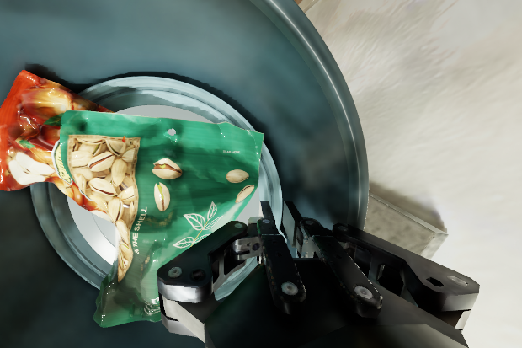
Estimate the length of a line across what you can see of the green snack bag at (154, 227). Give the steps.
Physical size ~ 16.3 cm
Endpoints: (147, 320), (163, 117)
Size in pixels = sqrt((163 - 147)**2 + (320 - 117)**2) = 204 px
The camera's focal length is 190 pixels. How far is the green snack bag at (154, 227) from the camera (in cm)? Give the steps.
Distance from the camera = focal length * physical size / size in pixels = 190 * 16.3 / 204 = 15.2 cm
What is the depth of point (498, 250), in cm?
15.1
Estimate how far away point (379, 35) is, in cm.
29.7
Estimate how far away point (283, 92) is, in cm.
11.6
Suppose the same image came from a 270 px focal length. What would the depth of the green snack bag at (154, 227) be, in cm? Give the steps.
Distance from the camera = focal length * physical size / size in pixels = 270 * 16.3 / 204 = 21.6 cm
